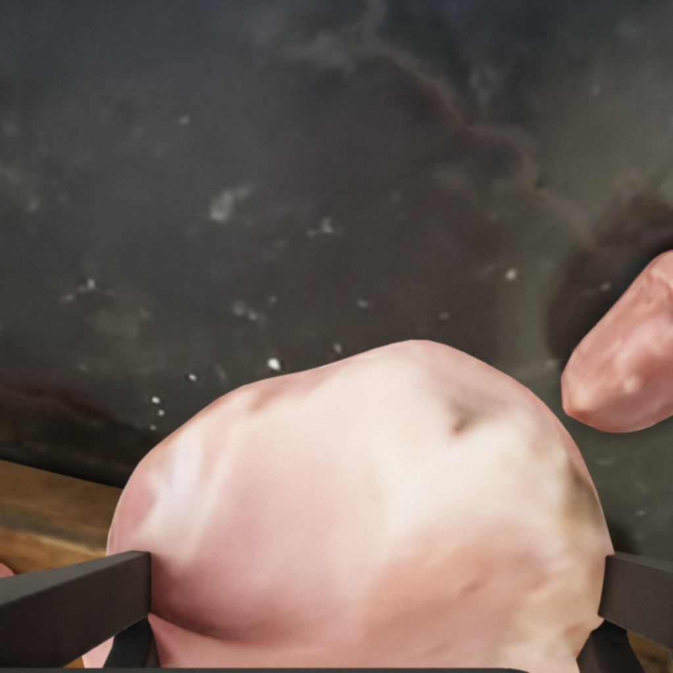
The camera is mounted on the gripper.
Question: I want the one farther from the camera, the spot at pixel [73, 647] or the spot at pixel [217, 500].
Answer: the spot at pixel [217, 500]

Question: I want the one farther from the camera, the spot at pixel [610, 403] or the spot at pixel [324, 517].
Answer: the spot at pixel [610, 403]

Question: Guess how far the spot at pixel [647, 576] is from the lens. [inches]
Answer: approximately 4.0 inches

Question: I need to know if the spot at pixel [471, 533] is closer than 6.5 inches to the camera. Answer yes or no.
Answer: yes

